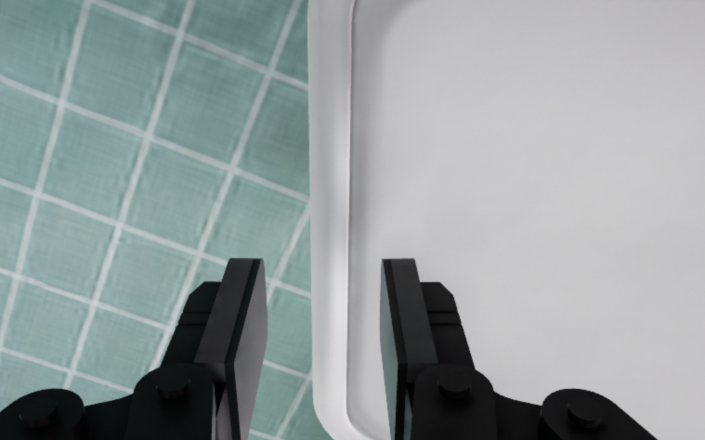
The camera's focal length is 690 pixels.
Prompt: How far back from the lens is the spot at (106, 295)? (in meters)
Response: 0.341 meters.

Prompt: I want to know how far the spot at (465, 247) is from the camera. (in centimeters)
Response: 16.4 centimeters.

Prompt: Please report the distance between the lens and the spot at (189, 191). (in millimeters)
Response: 315 millimeters.

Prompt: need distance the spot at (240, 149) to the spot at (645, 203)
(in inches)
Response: 7.5 inches.

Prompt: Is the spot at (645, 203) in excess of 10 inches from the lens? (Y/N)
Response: N.

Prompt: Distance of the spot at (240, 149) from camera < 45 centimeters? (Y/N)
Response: Y.

